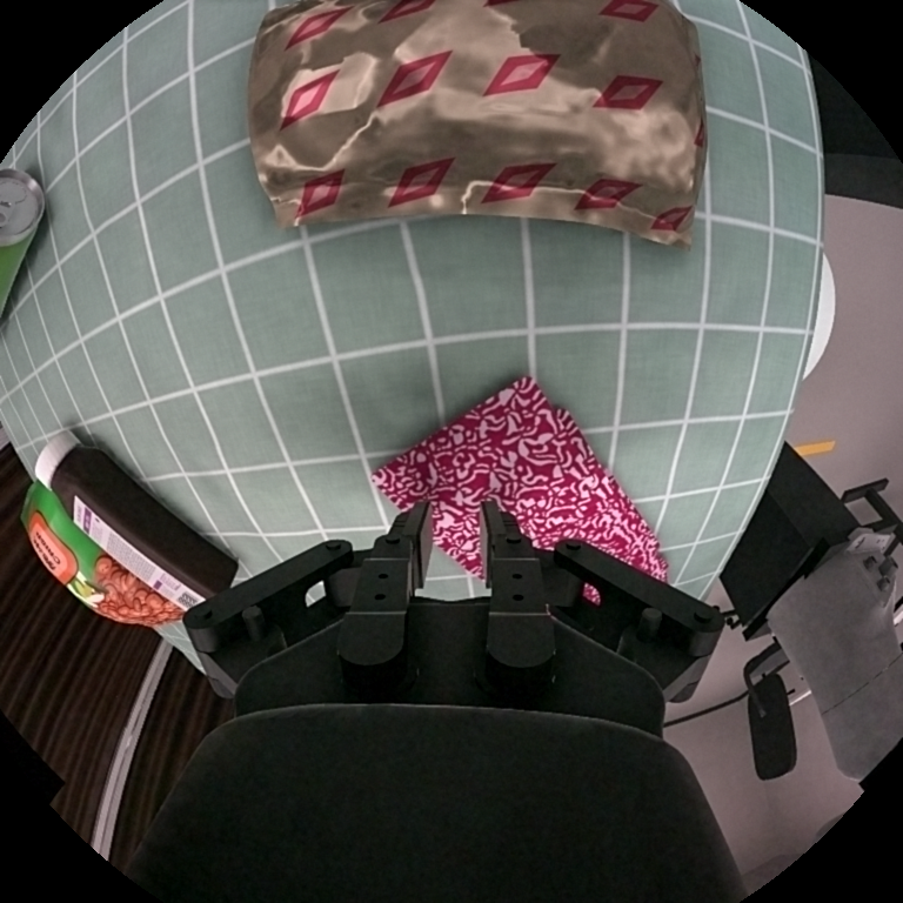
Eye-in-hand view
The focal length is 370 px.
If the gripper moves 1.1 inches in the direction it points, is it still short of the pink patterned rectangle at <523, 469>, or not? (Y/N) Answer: N
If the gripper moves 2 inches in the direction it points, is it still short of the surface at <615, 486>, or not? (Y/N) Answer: N
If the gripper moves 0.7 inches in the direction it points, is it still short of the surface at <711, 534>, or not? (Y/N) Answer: Y
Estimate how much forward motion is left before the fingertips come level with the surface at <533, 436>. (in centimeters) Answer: The remaining forward travel before the fingers are even with the surface at <533, 436> is 0.7 centimeters.
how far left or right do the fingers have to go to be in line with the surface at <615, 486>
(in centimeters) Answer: The left/right displacement of the surface at <615, 486> relative to the tool tip is 8.0 centimeters right.
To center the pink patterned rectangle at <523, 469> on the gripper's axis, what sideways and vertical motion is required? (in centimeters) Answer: To line the gripper up with the pink patterned rectangle at <523, 469> in its own frame, it should move 3.0 centimeters right and 2.2 centimeters up.
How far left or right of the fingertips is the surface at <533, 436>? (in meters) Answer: Centering the tool tip on the surface at <533, 436> calls for a sideways translation of 0.032 meters right.
